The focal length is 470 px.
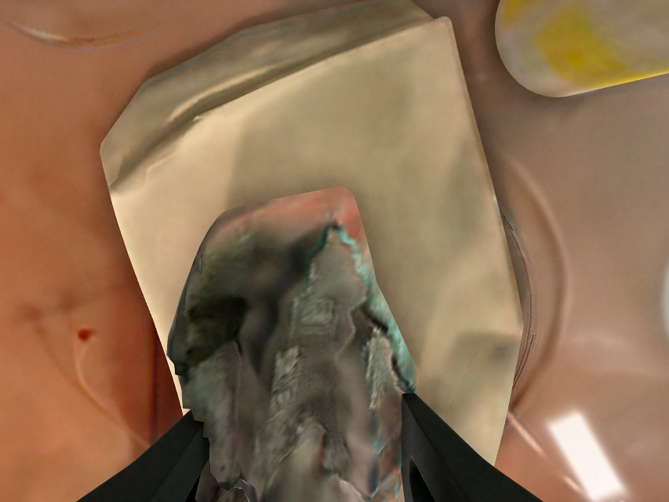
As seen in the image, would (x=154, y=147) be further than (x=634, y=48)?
Yes

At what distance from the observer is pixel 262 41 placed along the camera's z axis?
0.389 ft

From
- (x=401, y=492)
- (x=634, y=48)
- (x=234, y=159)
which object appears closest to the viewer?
(x=634, y=48)

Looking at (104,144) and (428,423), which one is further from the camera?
(104,144)

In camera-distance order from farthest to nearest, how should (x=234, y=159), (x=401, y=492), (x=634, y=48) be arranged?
(x=401, y=492) → (x=234, y=159) → (x=634, y=48)

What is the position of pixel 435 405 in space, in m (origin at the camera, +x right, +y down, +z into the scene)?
(0.028, 0.043, 0.132)

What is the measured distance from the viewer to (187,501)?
0.095 meters

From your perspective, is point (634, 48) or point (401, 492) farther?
point (401, 492)

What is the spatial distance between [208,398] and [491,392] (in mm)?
81

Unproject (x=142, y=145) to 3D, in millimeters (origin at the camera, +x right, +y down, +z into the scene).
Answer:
(-51, -28, 122)

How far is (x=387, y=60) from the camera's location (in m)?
0.118

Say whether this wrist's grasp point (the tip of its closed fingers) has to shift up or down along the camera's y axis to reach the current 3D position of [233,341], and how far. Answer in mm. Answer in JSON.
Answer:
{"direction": "up", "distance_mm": 20}

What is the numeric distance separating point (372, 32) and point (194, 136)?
52 millimetres

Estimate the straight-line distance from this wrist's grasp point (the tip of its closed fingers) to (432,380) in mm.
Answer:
37

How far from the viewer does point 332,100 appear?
11.9 centimetres

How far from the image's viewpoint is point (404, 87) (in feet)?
0.389

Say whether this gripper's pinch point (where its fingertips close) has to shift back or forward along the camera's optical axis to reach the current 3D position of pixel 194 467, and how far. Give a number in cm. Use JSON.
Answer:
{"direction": "back", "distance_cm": 2.7}

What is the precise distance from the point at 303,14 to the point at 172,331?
8.4 centimetres

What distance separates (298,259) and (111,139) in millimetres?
71

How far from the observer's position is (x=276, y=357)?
89 mm

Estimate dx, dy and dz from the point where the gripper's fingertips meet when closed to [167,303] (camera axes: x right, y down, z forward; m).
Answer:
(-0.039, -0.025, 0.010)

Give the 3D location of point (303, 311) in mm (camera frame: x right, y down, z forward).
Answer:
(-6, 11, 89)

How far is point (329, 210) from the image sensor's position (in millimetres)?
86

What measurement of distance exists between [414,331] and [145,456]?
75 mm

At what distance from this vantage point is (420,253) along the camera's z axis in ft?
0.414

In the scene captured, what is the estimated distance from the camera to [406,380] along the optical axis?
0.106 meters
